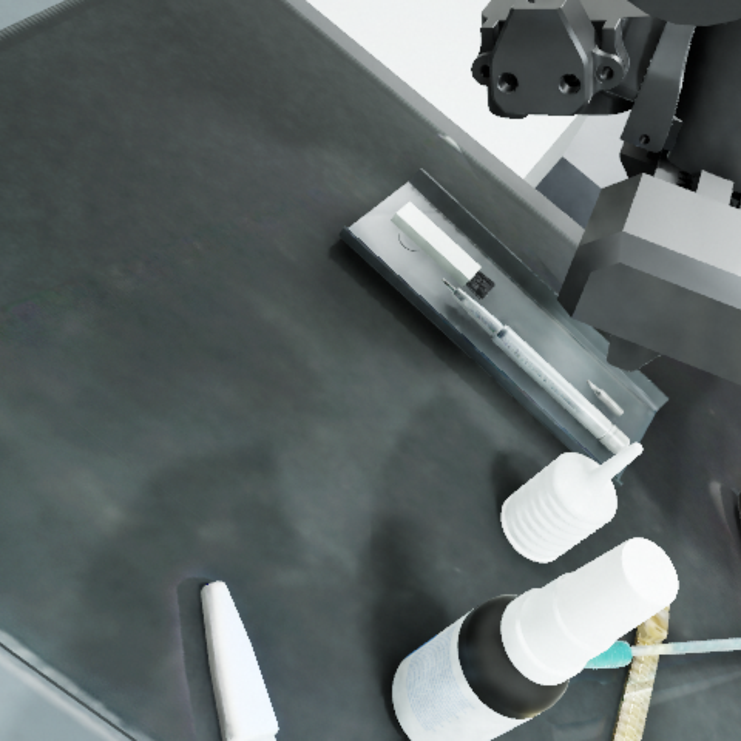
Q1. Of the silver precision screwdriver located at (609, 434) and the white spray bottle cap, which has the smaller depth?
A1. white spray bottle cap

Q2. Please tell me the depth of the dark spray bottle located at (468, 658) as seen from the camera. [millimeters] Just the number.
A2. 277

Q3. I need the width of the white spray bottle cap. [millimeters] Just the number.
A3. 19

